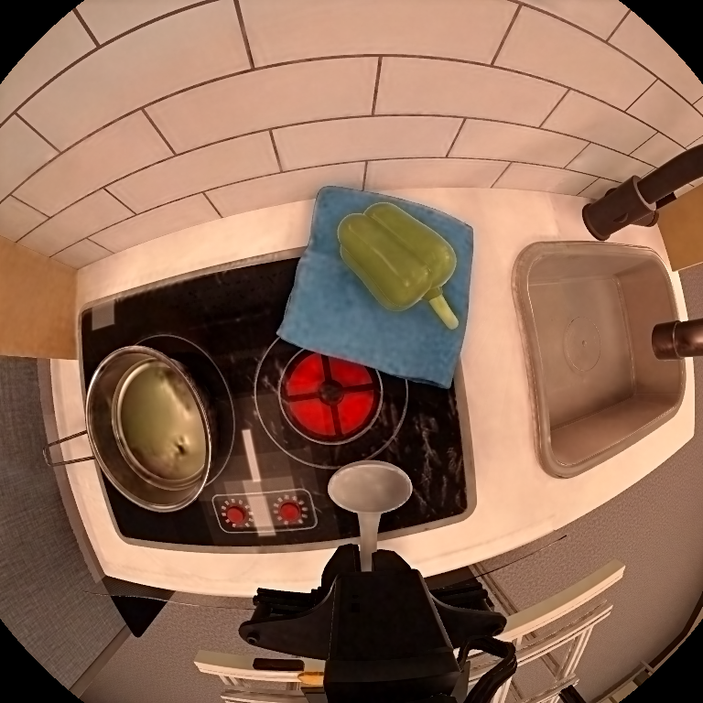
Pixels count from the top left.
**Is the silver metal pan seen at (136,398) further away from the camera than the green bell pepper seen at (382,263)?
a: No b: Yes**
b

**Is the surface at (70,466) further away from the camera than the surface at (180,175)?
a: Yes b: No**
a

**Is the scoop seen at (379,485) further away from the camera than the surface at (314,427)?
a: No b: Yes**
a

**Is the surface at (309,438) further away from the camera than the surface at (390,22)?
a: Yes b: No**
a

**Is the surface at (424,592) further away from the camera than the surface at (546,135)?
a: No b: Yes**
a

